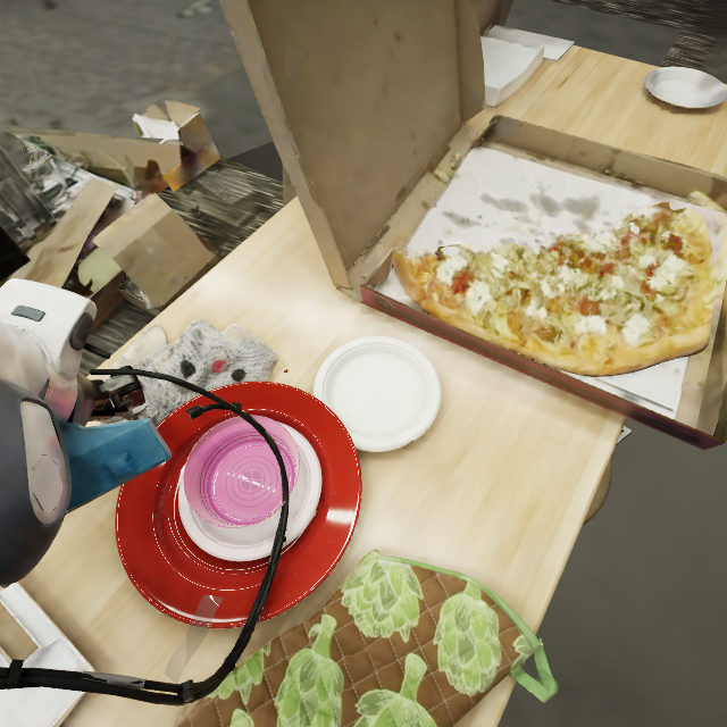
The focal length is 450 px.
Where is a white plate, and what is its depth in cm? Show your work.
Location: (389, 391)
Edge pixels: (344, 344), (419, 437)
Apparent span = √((419 - 344)² + (437 - 344)²) = 119 px
True span ≈ 15.2 cm
Distance from the camera = focal length · true span / apparent span = 450 · 15.2 / 119 = 57.5 cm
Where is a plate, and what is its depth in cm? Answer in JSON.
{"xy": [694, 81], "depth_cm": 92.4}
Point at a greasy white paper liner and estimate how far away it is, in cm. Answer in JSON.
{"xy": [533, 195], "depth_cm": 74.3}
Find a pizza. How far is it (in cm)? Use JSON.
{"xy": [670, 281], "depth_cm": 62.5}
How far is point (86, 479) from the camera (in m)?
0.34
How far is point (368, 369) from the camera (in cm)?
56.9
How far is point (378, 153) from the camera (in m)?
0.64
